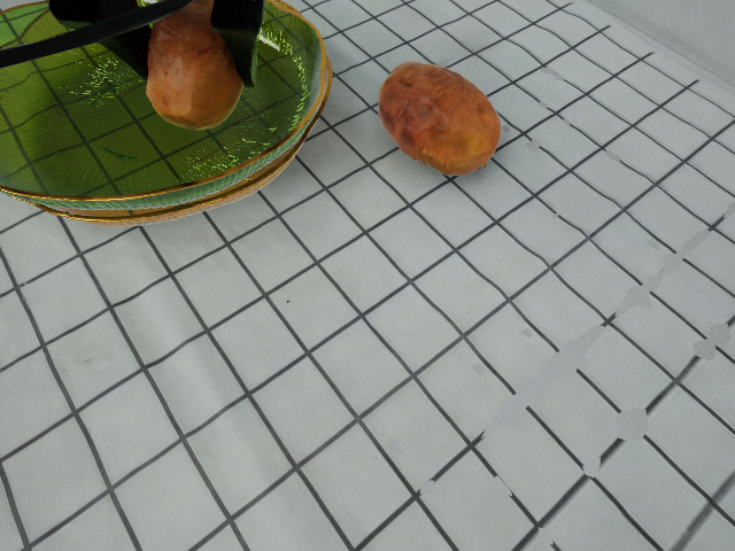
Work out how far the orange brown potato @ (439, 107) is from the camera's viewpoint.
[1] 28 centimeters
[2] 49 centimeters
[1] 28 centimeters
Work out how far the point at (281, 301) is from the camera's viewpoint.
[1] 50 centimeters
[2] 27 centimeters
[2] 27 centimeters
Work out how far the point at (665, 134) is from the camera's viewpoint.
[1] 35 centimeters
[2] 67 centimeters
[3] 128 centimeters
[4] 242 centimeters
[1] 35 centimeters
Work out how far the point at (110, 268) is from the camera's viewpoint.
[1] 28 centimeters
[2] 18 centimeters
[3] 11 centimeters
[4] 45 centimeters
[1] 28 centimeters
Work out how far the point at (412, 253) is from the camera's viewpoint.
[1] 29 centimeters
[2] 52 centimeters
[1] 29 centimeters
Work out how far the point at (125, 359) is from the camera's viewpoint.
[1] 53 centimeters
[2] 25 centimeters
[2] 25 centimeters
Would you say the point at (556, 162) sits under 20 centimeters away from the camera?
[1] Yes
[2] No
[2] No
